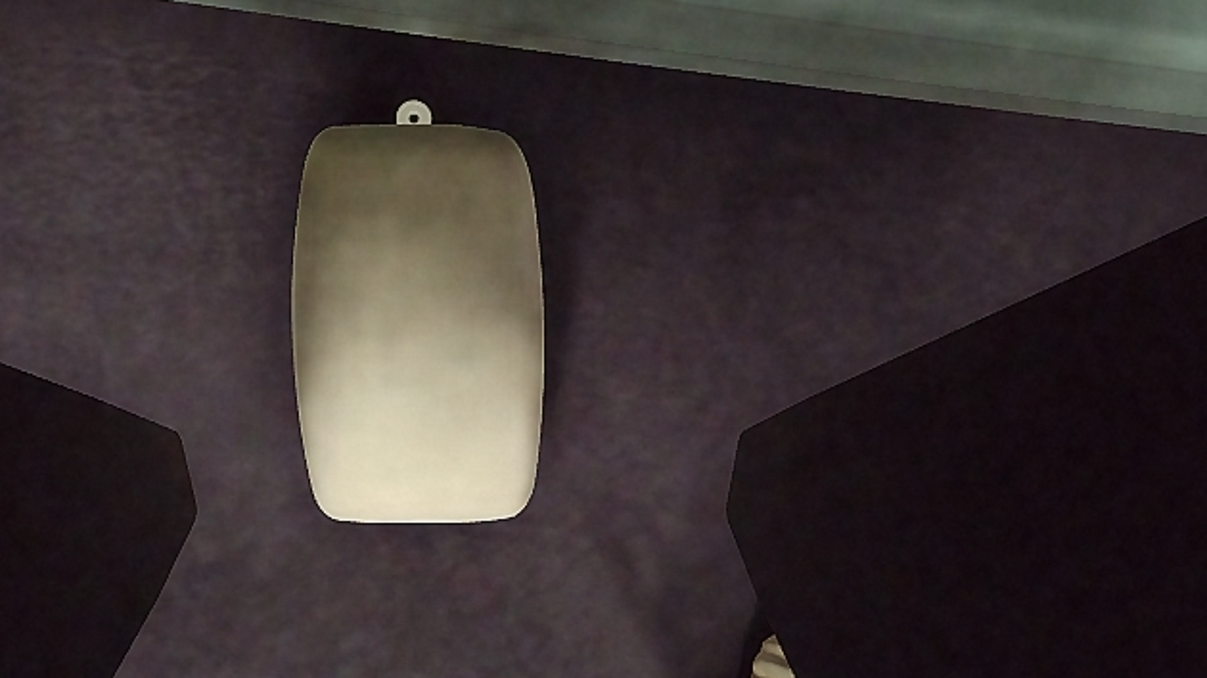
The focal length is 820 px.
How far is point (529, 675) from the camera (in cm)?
15.8
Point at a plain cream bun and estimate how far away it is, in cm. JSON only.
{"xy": [393, 305], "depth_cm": 10.9}
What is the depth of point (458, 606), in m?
0.156
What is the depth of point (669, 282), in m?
0.154
